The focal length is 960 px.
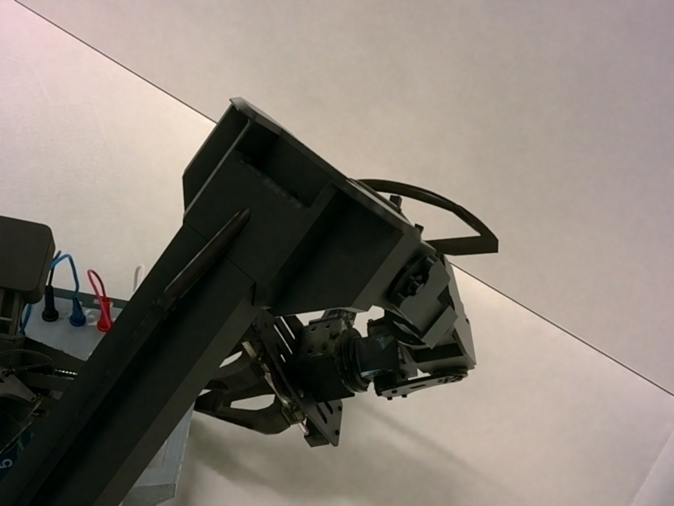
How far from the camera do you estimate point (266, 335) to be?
2.264ft

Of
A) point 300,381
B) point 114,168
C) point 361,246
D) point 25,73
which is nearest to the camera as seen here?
point 361,246

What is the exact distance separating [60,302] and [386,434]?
314 millimetres

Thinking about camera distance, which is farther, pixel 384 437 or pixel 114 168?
pixel 114 168

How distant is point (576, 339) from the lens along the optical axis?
3.321ft

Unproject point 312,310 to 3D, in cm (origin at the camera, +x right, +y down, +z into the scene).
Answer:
(-1.0, 2.2, 37.2)

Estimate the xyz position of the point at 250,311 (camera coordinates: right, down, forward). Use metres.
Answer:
(-0.034, 0.023, 0.374)

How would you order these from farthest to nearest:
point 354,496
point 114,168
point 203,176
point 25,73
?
1. point 25,73
2. point 114,168
3. point 354,496
4. point 203,176

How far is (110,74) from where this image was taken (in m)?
1.19

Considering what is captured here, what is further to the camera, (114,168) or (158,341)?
(114,168)

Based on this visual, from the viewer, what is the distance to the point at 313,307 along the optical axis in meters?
0.37

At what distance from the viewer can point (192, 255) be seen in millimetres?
373

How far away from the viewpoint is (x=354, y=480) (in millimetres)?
838

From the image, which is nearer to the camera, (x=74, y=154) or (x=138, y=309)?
(x=138, y=309)

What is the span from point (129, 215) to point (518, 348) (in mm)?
432

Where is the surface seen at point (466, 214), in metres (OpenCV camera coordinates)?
(0.090, -0.027, 0.666)

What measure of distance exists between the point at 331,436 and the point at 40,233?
287mm

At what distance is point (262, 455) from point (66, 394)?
0.47 metres

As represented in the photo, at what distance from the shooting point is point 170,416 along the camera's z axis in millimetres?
377

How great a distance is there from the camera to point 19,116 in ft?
3.60

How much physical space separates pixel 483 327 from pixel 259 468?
0.30 meters

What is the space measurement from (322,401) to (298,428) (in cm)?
12.8

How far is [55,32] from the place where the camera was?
1.23m
